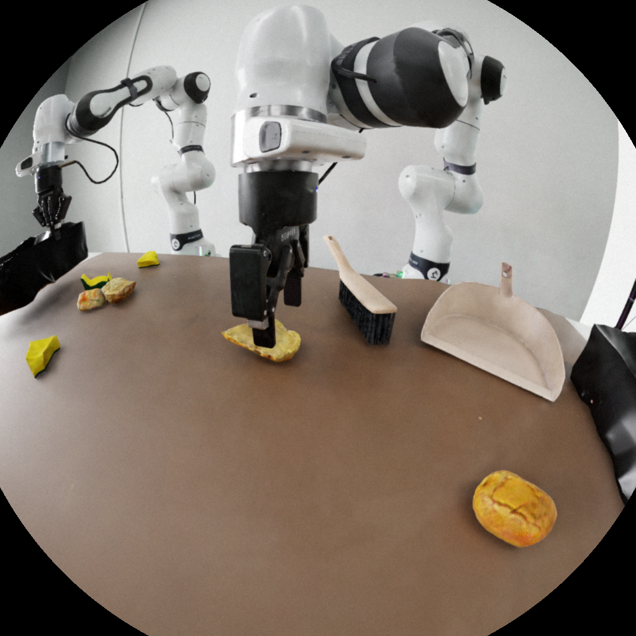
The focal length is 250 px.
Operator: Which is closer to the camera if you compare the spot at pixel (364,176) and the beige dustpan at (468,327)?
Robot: the beige dustpan at (468,327)
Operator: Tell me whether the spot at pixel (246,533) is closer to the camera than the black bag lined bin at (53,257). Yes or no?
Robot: yes
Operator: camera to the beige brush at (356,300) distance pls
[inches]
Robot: 13.8 in
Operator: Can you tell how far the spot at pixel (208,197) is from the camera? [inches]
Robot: 44.7 in
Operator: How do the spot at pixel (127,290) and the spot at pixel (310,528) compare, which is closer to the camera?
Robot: the spot at pixel (310,528)
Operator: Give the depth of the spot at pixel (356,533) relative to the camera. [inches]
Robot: 4.9 in
